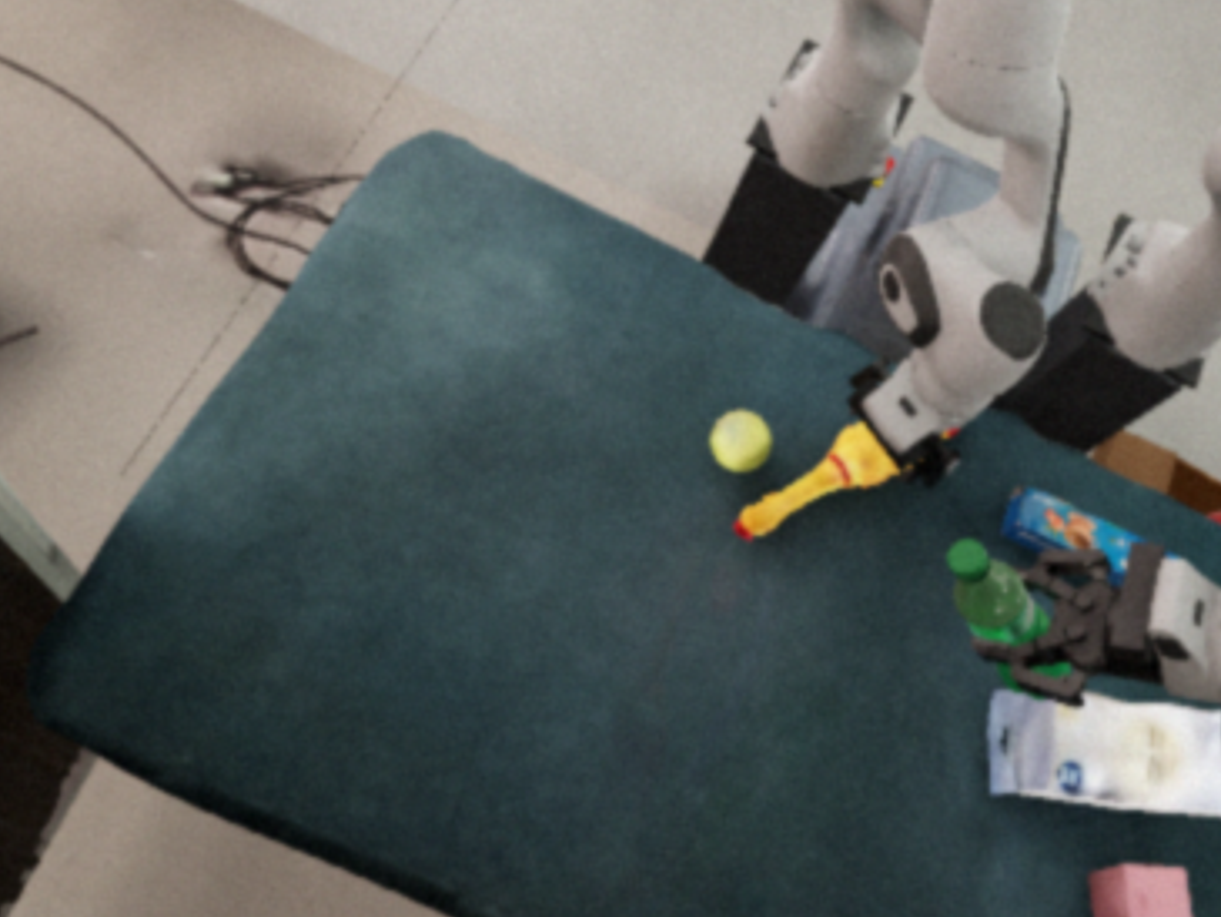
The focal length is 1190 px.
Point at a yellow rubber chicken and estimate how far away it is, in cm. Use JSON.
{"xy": [871, 460], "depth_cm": 132.2}
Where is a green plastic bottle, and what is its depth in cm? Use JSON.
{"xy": [1011, 620], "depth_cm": 101.8}
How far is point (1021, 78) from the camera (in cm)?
94.7
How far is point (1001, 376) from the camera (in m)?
1.070
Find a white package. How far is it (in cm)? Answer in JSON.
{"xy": [1102, 734], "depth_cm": 119.1}
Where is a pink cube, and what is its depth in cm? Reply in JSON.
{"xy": [1149, 891], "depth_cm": 116.8}
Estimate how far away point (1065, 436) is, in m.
1.754
